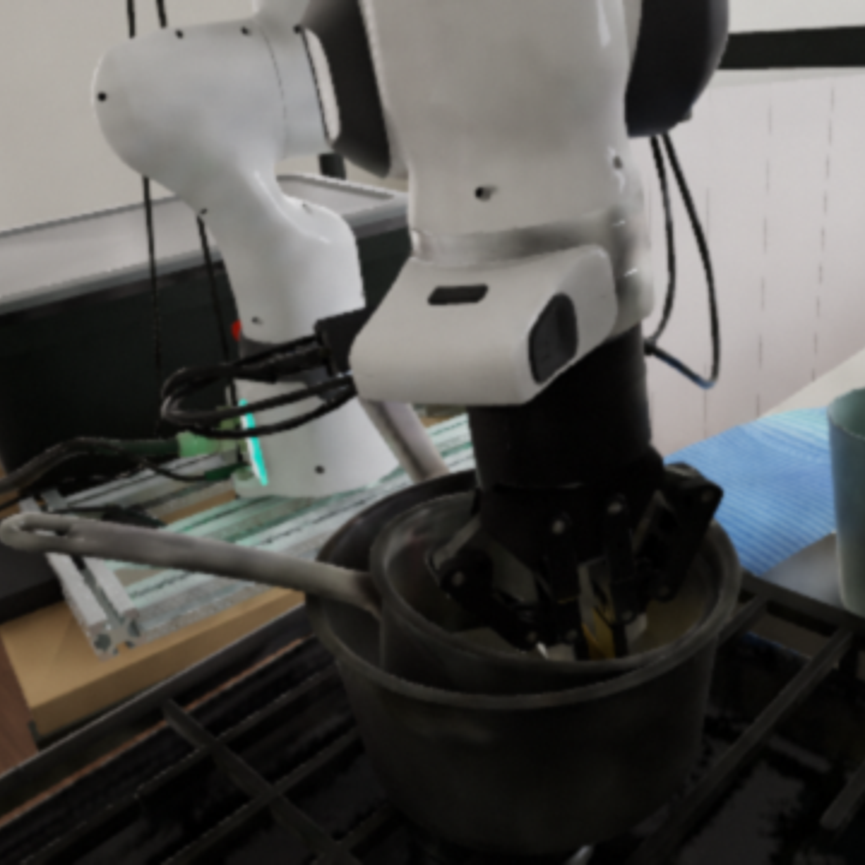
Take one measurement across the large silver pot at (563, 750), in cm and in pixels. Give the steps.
Actual size ~ 15.0 cm
Opposite edges: (360, 736), (710, 672)
Size in the image = sqrt((710 - 360)**2 + (736 - 672)**2) = 356 px
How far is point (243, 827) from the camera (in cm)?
43.0
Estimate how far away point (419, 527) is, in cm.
46.3
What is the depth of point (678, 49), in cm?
38.3
